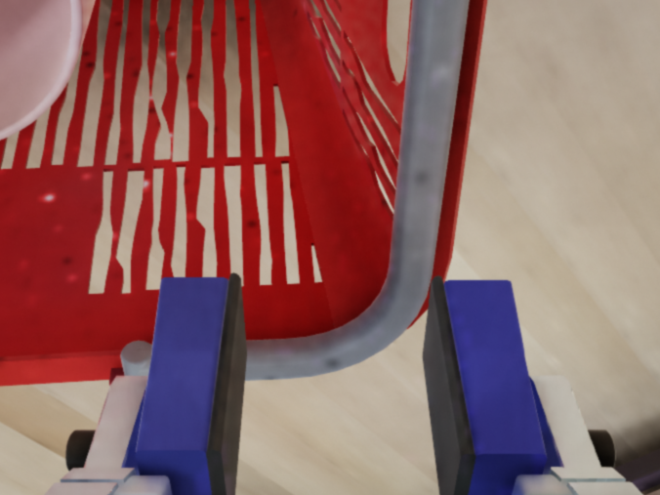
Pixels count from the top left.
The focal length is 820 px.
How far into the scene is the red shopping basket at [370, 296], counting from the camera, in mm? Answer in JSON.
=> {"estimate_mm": 199}
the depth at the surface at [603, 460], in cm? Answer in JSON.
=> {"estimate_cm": 11.0}
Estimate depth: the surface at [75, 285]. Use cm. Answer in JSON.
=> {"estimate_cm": 20.3}
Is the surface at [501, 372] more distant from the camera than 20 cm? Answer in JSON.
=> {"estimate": false}
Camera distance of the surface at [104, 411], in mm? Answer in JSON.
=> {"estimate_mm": 107}
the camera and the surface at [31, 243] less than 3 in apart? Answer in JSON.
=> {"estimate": false}
